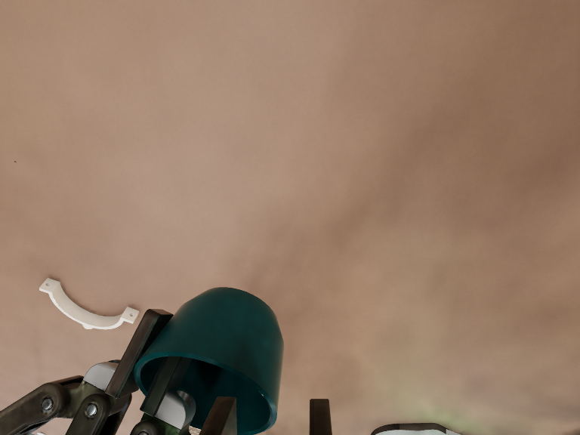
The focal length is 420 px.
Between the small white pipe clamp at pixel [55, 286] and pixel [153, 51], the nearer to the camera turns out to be pixel [153, 51].
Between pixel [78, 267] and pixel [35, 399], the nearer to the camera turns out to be pixel [35, 399].
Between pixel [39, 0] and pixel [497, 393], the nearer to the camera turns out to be pixel [39, 0].
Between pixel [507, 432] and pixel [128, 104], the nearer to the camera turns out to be pixel [128, 104].
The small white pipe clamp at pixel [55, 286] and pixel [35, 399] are 53.2 centimeters apart.
